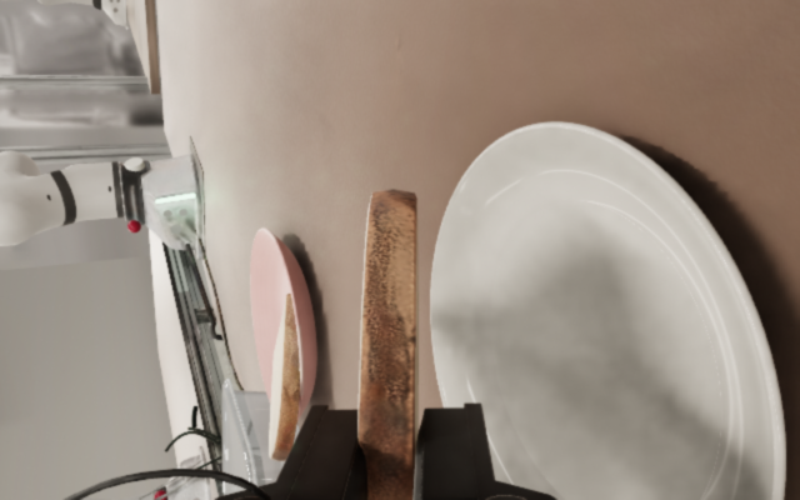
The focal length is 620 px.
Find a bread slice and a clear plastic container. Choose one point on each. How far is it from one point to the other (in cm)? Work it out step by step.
Bread slice: at (384, 336), depth ≈ 15.5 cm
Clear plastic container: at (234, 466), depth ≈ 70.2 cm
Offset across the image ≈ 28.9 cm
Depth offset = 70.2 − 15.5 = 54.7 cm
Total distance = √(offset across the image² + depth offset²) = √(28.9² + 54.7²) = 61.9 cm
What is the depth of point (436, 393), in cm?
36.7
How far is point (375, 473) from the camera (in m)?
0.147
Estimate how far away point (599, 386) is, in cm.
23.4
